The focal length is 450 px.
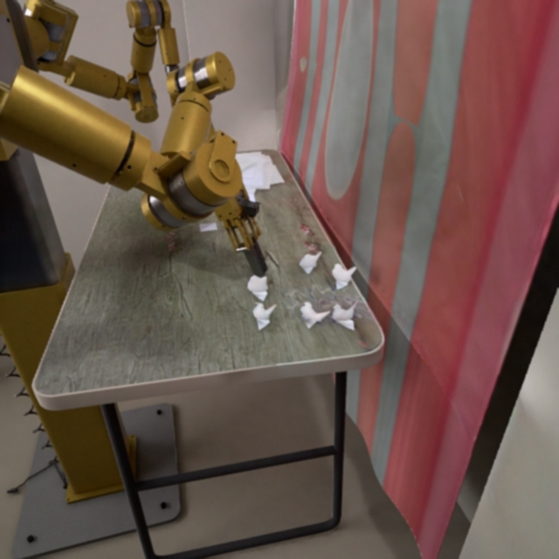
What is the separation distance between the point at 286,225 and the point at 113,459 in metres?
0.827

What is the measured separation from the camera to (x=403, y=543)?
48.06 inches

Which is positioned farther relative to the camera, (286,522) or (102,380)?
(286,522)

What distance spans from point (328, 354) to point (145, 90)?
41.91 inches

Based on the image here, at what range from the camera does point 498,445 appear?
3.562 feet

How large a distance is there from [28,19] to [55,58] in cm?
18.1

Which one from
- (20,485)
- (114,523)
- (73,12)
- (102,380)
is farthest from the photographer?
(20,485)

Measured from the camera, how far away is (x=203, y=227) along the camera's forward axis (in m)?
1.196

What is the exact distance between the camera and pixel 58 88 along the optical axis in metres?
0.495

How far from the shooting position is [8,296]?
96.2 centimetres

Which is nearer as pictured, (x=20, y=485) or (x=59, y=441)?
(x=59, y=441)

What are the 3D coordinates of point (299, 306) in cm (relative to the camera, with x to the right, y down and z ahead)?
(3.9, 5.2, 89.1)

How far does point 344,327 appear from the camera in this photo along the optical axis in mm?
830

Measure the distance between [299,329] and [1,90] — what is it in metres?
0.564

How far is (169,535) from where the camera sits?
49.32 inches

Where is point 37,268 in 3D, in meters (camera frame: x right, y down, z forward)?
(-0.511, -0.023, 0.956)

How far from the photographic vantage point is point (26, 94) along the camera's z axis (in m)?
0.466

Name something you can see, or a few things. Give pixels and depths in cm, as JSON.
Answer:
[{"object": "paper crane", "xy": [309, 320], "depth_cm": 84.7}]
